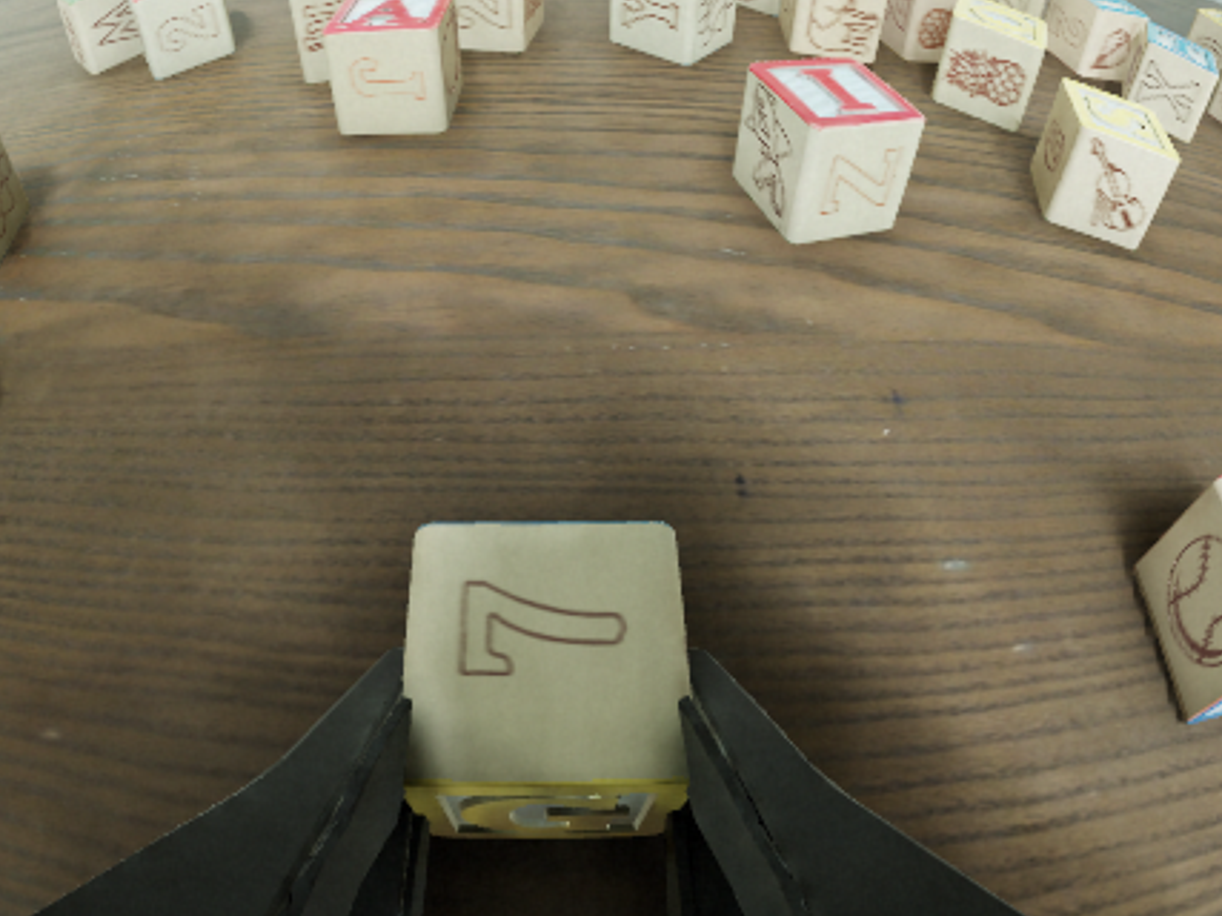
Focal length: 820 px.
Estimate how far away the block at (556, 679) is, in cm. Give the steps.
Actual size ≈ 2.9 cm
Edge pixels: (404, 679), (689, 679)
Size in pixels = 689 - 404 = 285 px
Distance from the camera = focal length × actual size / size in pixels = 820 × 2.9 / 285 = 8.3 cm
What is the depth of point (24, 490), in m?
0.133
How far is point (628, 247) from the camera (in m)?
0.170
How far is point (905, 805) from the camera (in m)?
0.098
